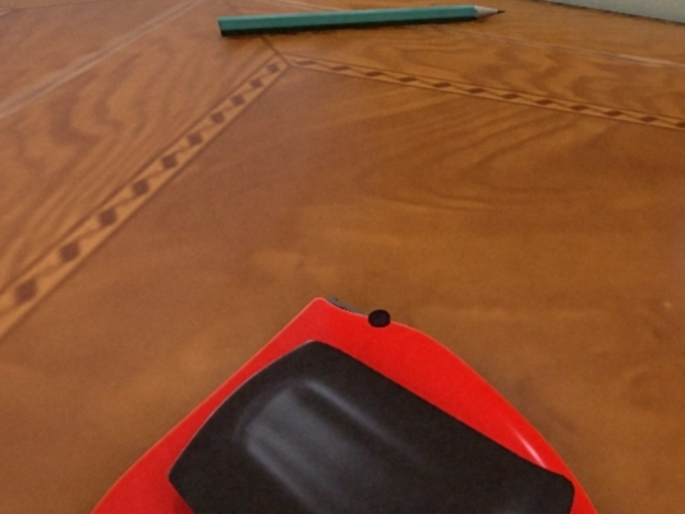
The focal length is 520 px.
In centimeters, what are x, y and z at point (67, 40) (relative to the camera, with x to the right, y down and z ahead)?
(-11.5, -9.8, 30.2)

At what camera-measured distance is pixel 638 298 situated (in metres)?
0.14

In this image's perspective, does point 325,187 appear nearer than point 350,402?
No

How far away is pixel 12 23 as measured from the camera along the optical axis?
0.32 meters

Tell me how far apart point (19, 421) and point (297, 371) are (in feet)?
0.27

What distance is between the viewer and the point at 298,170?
0.682 feet

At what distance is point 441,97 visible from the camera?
245mm

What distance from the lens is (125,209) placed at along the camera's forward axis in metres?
0.20

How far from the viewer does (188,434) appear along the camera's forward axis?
0.09m

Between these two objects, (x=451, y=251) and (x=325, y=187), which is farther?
(x=325, y=187)

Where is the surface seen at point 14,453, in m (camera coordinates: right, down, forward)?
(-0.064, 0.043, 0.135)

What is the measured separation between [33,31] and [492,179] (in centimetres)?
23.6

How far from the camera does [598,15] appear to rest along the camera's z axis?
0.32 metres

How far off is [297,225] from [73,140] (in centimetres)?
9.7

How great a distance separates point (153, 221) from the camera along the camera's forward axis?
0.629 ft

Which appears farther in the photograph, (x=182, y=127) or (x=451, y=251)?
(x=182, y=127)

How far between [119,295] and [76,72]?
0.485 ft
